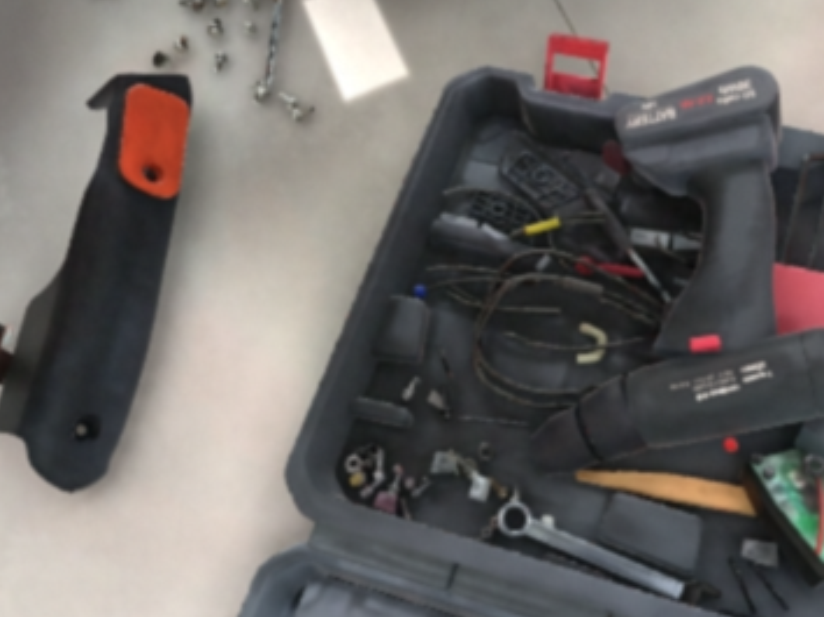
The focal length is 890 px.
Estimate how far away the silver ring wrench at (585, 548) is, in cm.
51.9
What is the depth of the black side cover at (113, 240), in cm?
60.1
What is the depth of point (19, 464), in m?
0.592
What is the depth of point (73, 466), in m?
0.554
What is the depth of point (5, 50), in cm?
72.6
